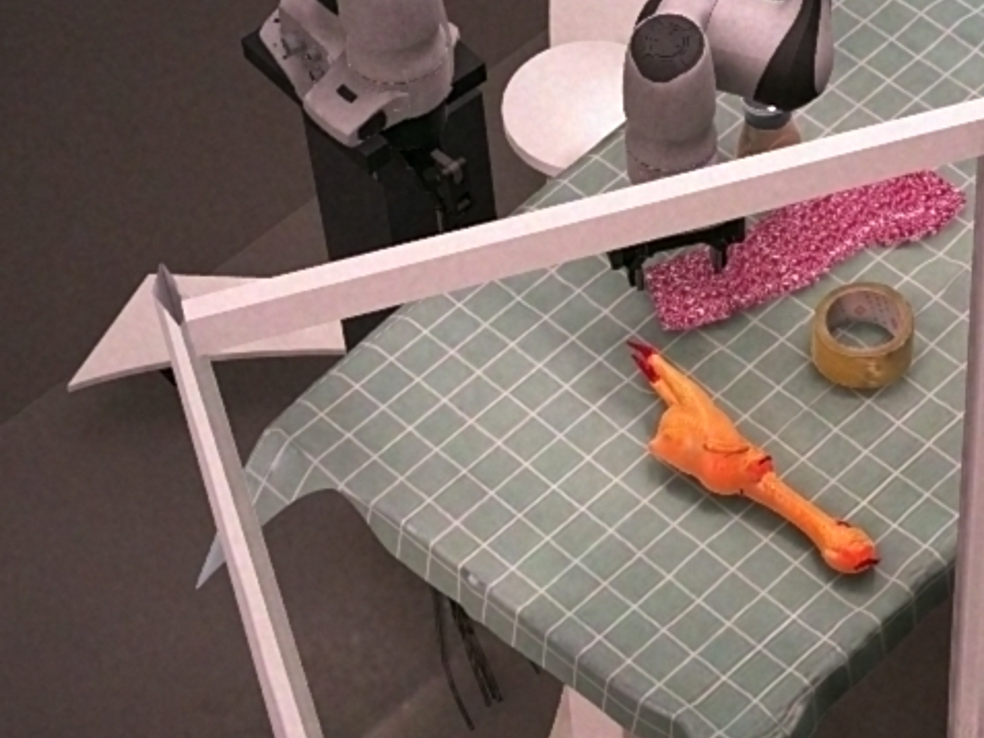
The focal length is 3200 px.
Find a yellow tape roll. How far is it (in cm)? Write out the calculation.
Position in the image: (853, 361)
Edge pixels: (863, 282), (863, 387)
Size in pixels = 387 − 282 = 105 px
Physical size ≈ 10.7 cm
Distance from the camera = focal length × physical size / size in pixels = 3200 × 10.7 / 105 = 326.1 cm
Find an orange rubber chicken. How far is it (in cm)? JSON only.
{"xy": [720, 462], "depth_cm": 305.1}
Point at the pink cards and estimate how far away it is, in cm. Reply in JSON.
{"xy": [830, 254], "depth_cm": 326.1}
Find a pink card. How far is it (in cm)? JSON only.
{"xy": [685, 289], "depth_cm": 322.6}
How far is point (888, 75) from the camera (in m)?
3.41
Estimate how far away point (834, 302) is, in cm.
316.9
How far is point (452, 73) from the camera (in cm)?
337.7
